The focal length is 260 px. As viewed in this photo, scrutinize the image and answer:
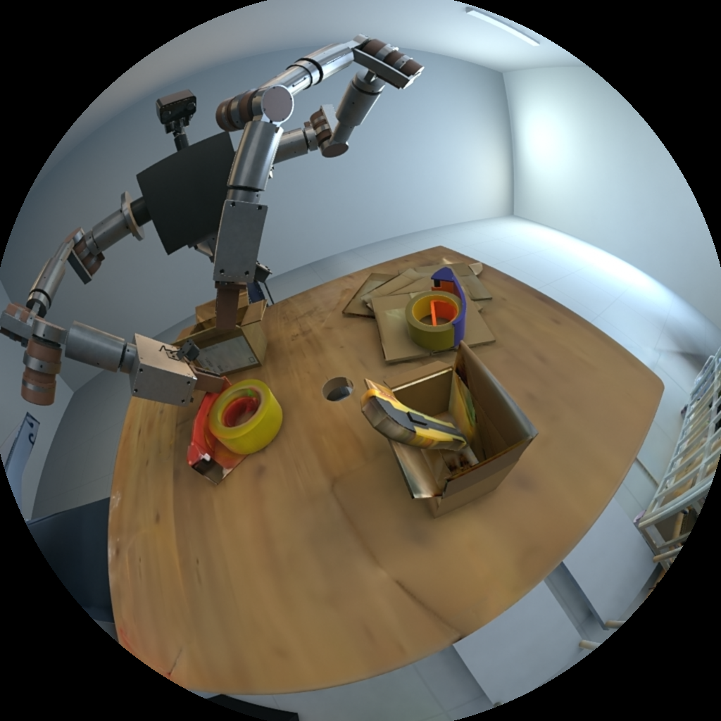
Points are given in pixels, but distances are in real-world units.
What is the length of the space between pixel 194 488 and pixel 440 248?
2.948ft

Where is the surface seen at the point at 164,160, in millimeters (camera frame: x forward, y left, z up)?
(389, 523, 532)

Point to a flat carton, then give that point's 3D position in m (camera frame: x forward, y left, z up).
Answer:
(394, 344), at (0.431, -0.058, 0.027)

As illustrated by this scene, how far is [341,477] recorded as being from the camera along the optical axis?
0.969 ft

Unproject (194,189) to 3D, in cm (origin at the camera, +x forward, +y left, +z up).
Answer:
(48.5, 45.1, 46.4)

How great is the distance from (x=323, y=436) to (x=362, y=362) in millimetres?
150

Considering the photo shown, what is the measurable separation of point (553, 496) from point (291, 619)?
0.327 metres

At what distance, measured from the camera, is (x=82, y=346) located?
177mm

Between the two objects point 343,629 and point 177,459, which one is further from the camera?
point 177,459

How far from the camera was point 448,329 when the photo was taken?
370 mm

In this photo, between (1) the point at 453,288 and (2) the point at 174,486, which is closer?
(2) the point at 174,486

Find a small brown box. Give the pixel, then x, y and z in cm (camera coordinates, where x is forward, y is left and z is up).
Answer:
(503, 434), at (20.3, -13.0, -6.8)

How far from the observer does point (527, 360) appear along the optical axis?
36.7 centimetres

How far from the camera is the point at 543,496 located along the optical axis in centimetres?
21.7

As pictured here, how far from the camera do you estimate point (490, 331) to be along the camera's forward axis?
16.71 inches

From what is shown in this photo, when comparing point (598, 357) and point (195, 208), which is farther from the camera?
point (195, 208)

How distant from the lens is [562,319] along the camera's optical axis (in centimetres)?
42.1

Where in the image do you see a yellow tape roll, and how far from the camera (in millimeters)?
[271,410], 345 millimeters

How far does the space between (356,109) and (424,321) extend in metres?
0.510

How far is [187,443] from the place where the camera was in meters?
0.369
